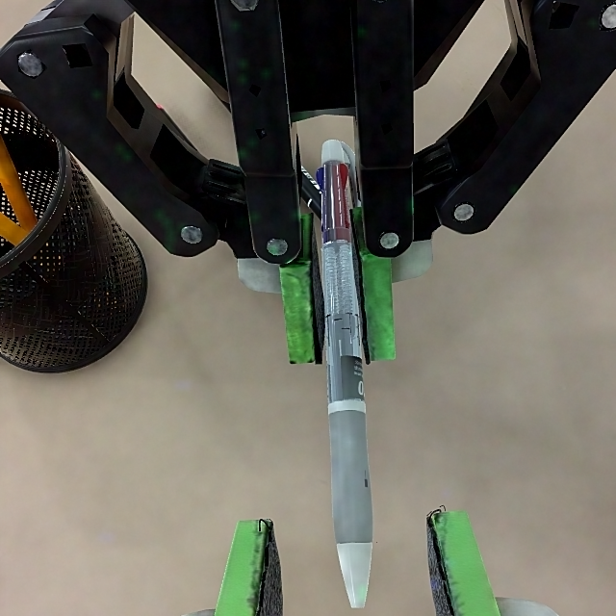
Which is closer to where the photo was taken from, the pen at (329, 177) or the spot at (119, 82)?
The spot at (119, 82)

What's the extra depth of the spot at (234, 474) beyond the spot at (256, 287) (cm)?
Around 10.7cm

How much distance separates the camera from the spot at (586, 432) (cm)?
Around 28.1cm

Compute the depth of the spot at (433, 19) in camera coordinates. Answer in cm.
Around 13.3cm

